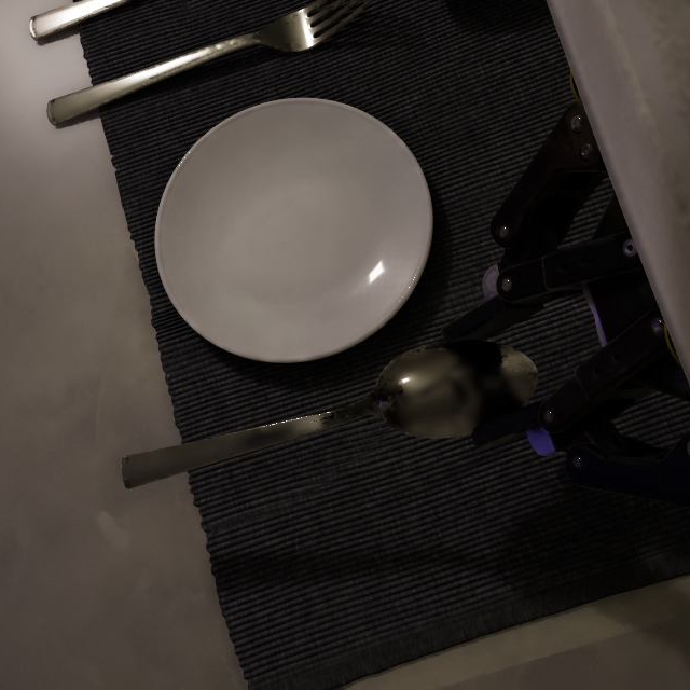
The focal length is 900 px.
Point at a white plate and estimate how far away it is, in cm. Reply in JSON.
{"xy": [334, 248], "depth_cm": 44.8}
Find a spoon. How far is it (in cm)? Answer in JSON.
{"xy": [454, 380], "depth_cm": 34.6}
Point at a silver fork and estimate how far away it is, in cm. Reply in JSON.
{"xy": [293, 33], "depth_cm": 48.6}
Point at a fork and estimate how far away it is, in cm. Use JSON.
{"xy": [66, 14], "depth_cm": 51.6}
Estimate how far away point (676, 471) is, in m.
0.271
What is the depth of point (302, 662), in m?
0.406
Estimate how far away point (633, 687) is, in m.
0.381
